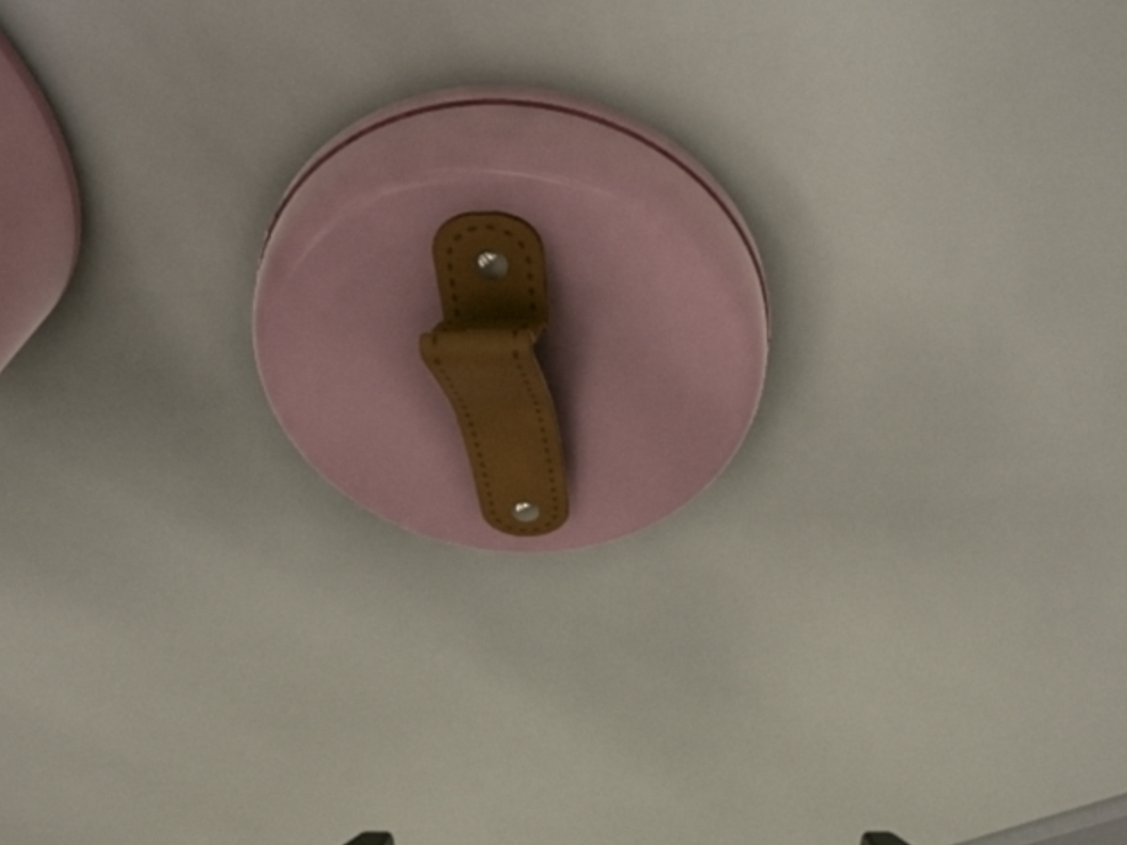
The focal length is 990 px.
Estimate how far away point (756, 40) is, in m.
0.178
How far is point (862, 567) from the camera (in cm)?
28.0
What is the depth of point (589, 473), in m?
0.222
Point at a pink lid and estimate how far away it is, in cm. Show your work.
Pixel: (393, 307)
Opposite edges: (256, 287), (768, 351)
Size in pixels = √((768 - 256)² + (351 - 287)²) = 516 px
Physical size ≈ 10.0 cm
Distance = focal length · physical size / size in pixels = 990 · 10.0 / 516 = 19.2 cm
